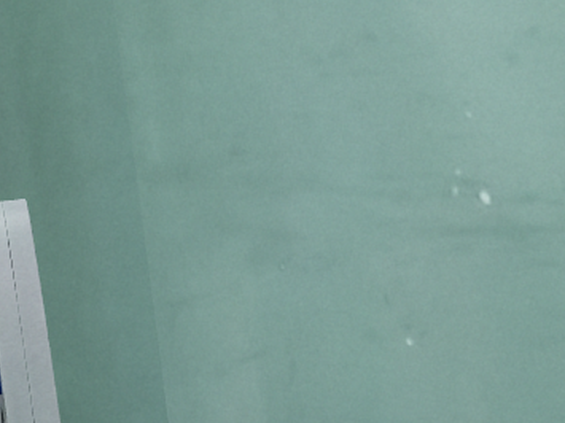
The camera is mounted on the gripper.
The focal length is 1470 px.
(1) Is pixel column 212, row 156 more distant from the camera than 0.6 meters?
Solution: Yes.
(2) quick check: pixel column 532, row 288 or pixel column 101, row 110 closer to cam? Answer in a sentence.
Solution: The closer one is pixel column 532, row 288.
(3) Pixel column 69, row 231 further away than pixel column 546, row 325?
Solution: Yes.
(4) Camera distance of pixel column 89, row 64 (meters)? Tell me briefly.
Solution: Maybe 1.29 meters.
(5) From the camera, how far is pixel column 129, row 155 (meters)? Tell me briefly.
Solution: 1.27 meters.
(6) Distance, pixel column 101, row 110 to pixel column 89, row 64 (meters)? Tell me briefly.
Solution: About 0.04 meters apart.
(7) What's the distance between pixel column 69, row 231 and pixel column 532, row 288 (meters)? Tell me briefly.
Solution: Close to 0.53 meters.
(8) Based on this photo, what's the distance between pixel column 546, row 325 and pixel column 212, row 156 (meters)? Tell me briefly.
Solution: Just about 0.34 meters.
